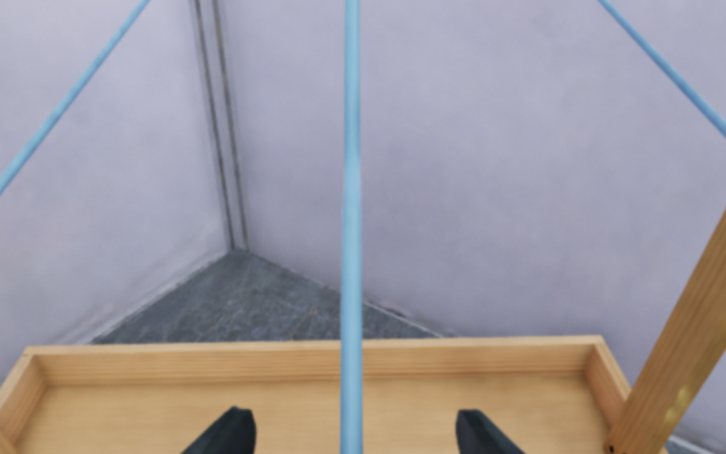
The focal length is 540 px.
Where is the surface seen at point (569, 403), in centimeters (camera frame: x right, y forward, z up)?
(20.2, 52.7, -17.3)

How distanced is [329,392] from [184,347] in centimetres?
14.9

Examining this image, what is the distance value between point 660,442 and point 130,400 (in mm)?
471

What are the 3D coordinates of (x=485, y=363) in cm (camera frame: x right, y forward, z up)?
(12.3, 54.1, -13.8)

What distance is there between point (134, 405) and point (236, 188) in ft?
1.076

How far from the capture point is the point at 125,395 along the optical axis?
52.8 cm

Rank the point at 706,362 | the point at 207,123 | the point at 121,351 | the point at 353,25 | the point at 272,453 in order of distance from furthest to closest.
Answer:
the point at 207,123 > the point at 121,351 > the point at 272,453 > the point at 706,362 > the point at 353,25

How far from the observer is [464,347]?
20.74 inches

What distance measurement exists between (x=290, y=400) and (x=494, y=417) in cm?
19.8

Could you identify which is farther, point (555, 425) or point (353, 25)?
point (555, 425)

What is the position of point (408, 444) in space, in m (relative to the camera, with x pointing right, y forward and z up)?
(0.042, 0.486, -0.198)

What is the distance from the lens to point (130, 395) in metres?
0.528

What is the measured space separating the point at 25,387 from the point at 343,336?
0.528 metres

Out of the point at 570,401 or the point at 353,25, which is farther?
the point at 570,401

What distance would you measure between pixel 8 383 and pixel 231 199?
35.3 centimetres

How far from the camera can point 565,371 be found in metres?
0.552

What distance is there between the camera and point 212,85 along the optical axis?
0.665 m

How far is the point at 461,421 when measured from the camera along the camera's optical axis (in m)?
0.116

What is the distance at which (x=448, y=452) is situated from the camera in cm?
48.0

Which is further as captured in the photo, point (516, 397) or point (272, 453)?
point (516, 397)

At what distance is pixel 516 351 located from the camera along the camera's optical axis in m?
0.533

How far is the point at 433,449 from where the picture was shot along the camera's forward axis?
0.482 metres

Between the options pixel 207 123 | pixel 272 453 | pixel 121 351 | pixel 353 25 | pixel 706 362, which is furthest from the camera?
pixel 207 123
